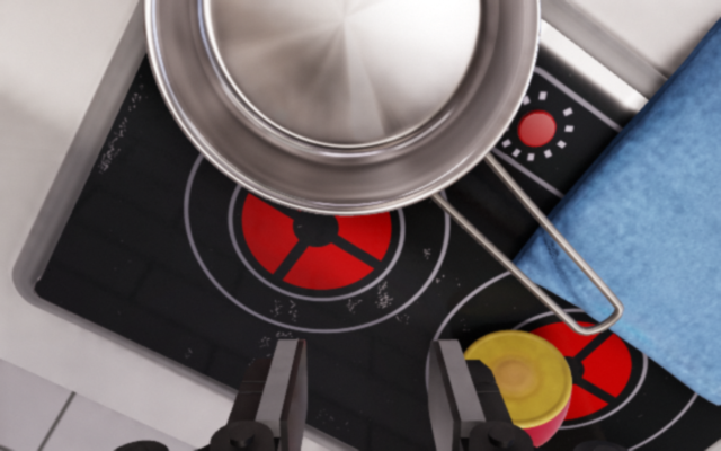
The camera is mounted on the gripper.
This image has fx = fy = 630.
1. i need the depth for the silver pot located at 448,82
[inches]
around 7.6 in
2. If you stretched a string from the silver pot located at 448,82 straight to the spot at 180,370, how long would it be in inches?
around 6.1 in
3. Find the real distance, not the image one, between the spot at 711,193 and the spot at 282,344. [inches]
around 5.6 in
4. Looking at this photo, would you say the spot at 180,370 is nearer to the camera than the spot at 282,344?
no
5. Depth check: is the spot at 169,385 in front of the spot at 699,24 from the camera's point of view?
no
